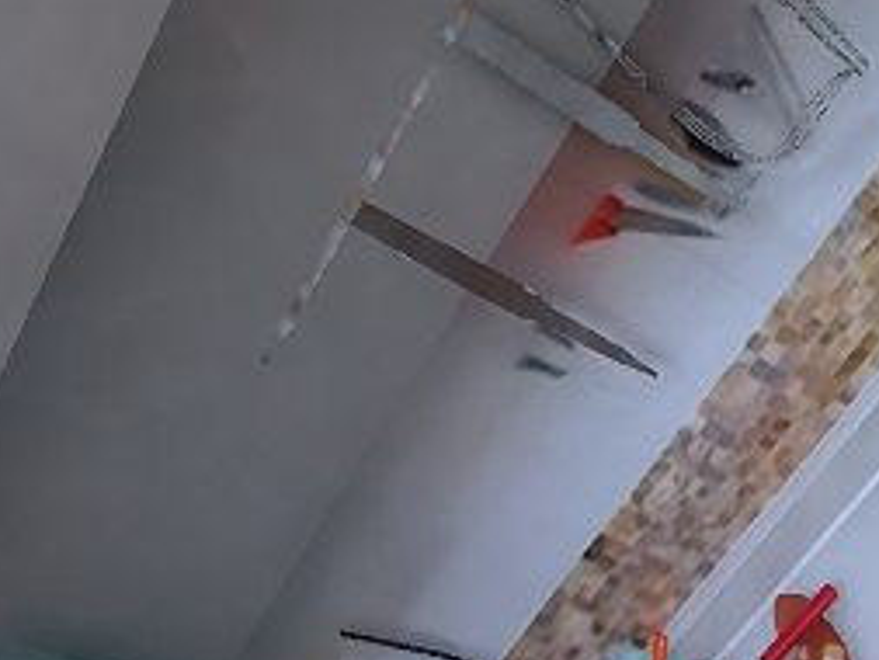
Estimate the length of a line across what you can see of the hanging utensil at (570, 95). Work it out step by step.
Real size ≈ 27.8 cm
Opposite edges: (462, 23), (749, 214)
Apparent size = √((749 − 462)² + (214 − 23)²) = 345 px
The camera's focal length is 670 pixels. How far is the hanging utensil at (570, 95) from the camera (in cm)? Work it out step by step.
Distance = focal length × real size ÷ apparent size = 670 × 27.8 ÷ 345 = 54.0 cm
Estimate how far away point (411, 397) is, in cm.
61.5
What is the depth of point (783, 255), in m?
0.611
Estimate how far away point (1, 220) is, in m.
0.419
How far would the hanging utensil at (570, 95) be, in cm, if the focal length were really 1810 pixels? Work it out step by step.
Distance = focal length × real size ÷ apparent size = 1810 × 27.8 ÷ 345 = 145.8 cm
